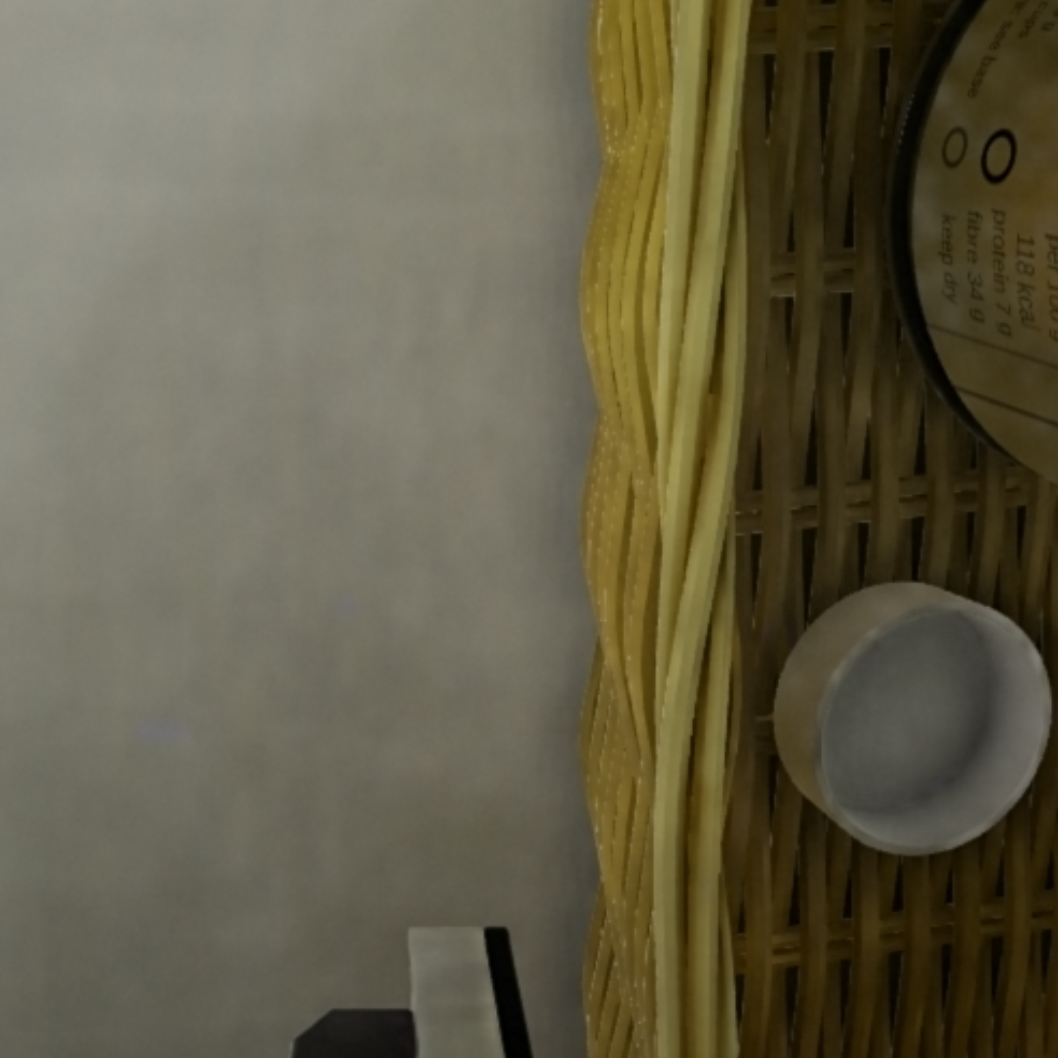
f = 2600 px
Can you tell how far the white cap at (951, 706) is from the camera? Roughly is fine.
30 cm

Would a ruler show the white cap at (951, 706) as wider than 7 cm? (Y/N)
N

